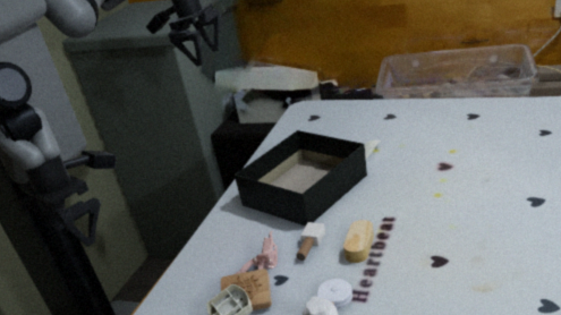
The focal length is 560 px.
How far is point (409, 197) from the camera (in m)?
1.02
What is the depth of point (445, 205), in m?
0.98
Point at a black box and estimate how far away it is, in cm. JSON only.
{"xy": [286, 181], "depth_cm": 113.2}
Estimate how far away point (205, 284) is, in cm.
91.3
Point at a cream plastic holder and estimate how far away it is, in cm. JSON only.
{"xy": [226, 300], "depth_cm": 82.0}
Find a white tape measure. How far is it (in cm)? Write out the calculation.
Location: (333, 289)
Edge pixels: (322, 283), (351, 300)
Size in pixels = sqrt((351 - 322)^2 + (300 - 283)^2) = 34 px
True size: about 5.1 cm
Depth = focal length * true size / size in pixels = 560 * 5.1 / 34 = 84.0 cm
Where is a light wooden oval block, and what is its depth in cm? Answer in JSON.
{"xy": [364, 230], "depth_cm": 92.0}
